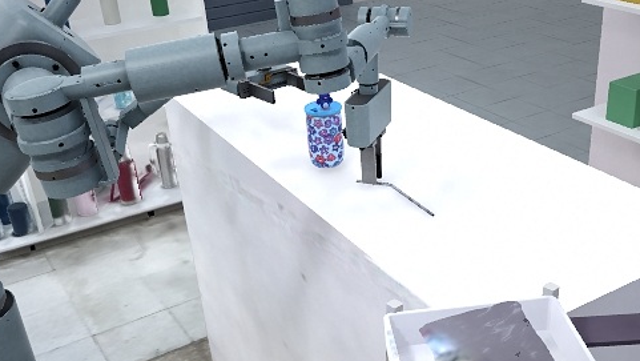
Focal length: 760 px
Along the camera's viewing axis, the spot at pixel 188,319 is 2.90 metres out.
Ranking the spot at pixel 160,308 and the blue printed tumbler at 322,153 by depth, the farther comes out as the spot at pixel 160,308.
Measured from the camera, the closer of the spot at pixel 288,51 and the spot at pixel 152,275 is the spot at pixel 288,51.
A string stretched from the spot at pixel 276,63 to the spot at pixel 64,111 would measure 0.29 metres.
In this image, the depth of the spot at pixel 623,88 is roughly 2.44 metres.
